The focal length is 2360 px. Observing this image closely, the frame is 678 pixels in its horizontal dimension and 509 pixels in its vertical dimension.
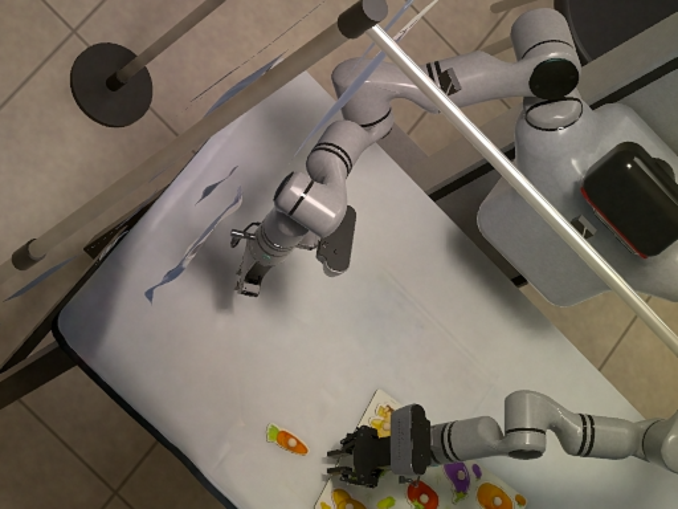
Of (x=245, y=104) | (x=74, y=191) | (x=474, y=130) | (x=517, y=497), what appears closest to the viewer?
(x=474, y=130)

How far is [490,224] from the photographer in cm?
342.1

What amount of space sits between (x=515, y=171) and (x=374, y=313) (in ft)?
4.056

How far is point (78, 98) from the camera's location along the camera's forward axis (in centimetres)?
424.7

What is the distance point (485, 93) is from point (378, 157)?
0.463 metres

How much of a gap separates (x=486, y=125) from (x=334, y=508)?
731mm

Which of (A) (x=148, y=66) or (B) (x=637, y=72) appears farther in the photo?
(A) (x=148, y=66)

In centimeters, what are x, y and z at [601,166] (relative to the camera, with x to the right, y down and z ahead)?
(35.2, -11.8, 316.2)

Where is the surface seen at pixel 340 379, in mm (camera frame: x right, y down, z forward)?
(3, 185, 3490)

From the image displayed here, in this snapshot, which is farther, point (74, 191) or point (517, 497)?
point (74, 191)

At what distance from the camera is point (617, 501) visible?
144.79 inches

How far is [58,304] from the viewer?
392.4 cm

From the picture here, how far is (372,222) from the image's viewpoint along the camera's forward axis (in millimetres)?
3595

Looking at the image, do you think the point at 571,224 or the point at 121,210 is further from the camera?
the point at 121,210

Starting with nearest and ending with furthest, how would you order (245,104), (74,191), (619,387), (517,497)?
(245,104)
(517,497)
(74,191)
(619,387)

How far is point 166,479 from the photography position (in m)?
4.140

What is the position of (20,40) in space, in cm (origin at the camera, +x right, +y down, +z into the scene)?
(-57.1, -38.3, 423.5)

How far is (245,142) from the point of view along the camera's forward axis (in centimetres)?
352.1

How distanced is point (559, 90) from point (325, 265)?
395 millimetres

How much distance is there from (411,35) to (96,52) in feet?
2.292

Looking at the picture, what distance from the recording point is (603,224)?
3277mm

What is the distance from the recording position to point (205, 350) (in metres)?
3.392

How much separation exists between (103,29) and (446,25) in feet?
2.485
